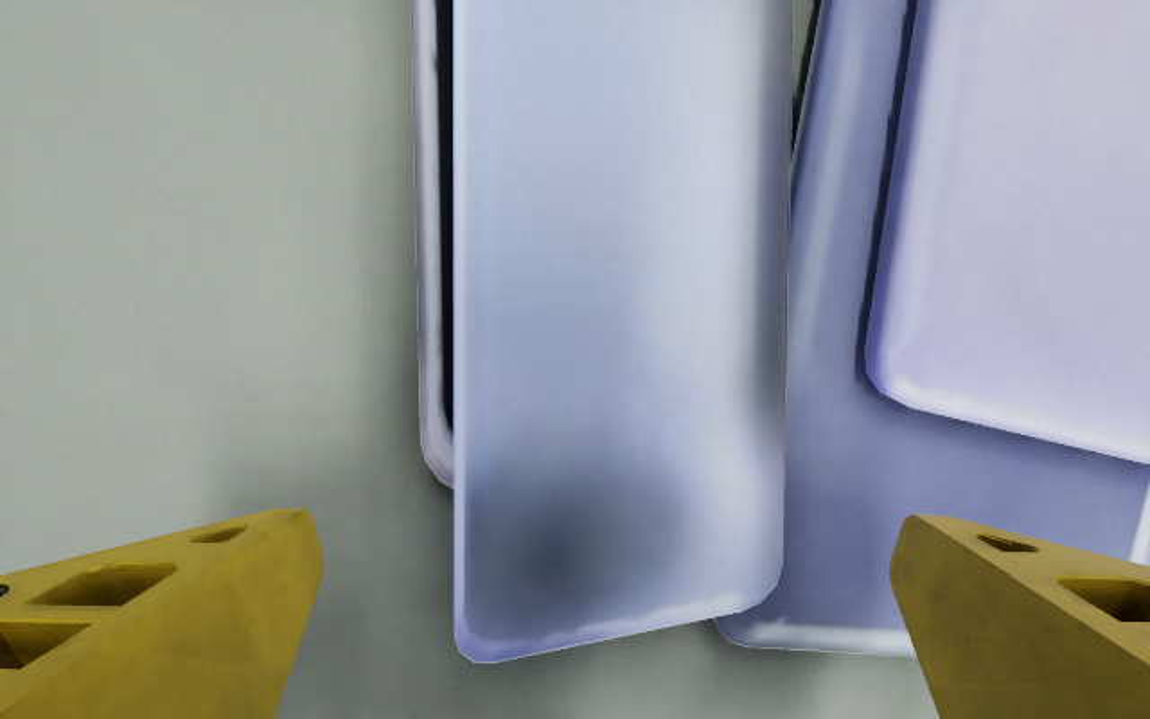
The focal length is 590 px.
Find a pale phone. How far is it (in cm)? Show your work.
Pixel: (626, 105)
Opposite edges: (455, 331), (786, 331)
Size in the image = 786 - 455 = 331 px
Physical size ≈ 6.6 cm
Depth = focal length × physical size / size in the image = 590 × 6.6 / 331 = 11.8 cm
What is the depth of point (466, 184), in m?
0.12
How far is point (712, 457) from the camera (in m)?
0.12
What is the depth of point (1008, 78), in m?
0.11
